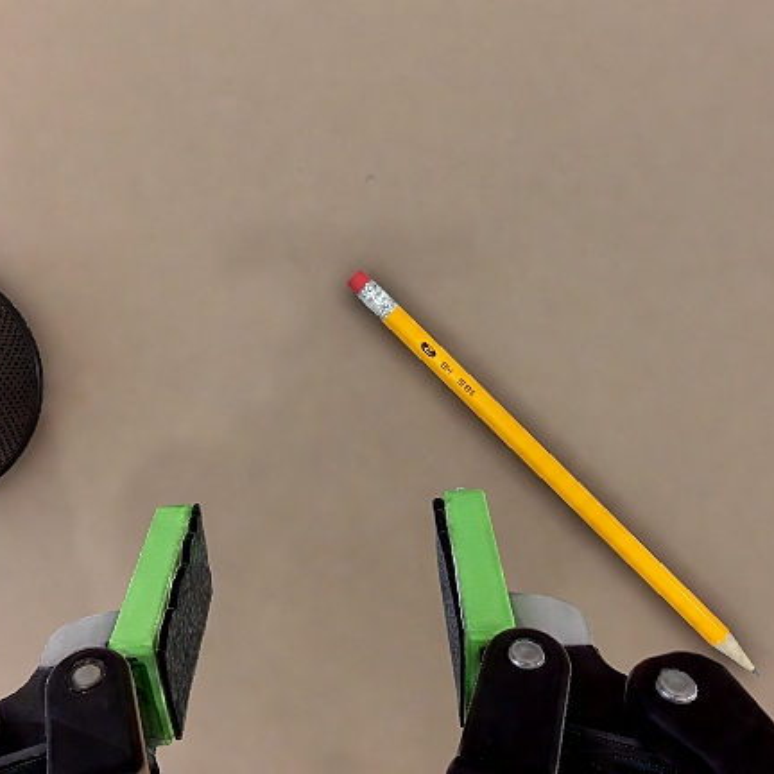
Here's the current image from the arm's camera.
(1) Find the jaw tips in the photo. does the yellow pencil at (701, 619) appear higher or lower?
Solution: The yellow pencil at (701, 619) is lower in the photo.
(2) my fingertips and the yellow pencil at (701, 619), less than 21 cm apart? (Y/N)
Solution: Y.
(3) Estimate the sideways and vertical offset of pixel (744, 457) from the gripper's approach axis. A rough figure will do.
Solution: It's 13 cm to the right and 4 cm down.
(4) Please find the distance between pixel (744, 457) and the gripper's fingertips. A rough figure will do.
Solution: 17 cm.
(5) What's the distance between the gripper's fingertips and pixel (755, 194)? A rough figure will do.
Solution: That's about 19 cm.
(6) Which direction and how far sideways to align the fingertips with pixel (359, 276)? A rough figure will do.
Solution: Roughly 1 cm to the right for pixel (359, 276).
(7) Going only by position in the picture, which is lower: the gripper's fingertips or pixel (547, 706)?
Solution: Pixel (547, 706) is lower in the picture.
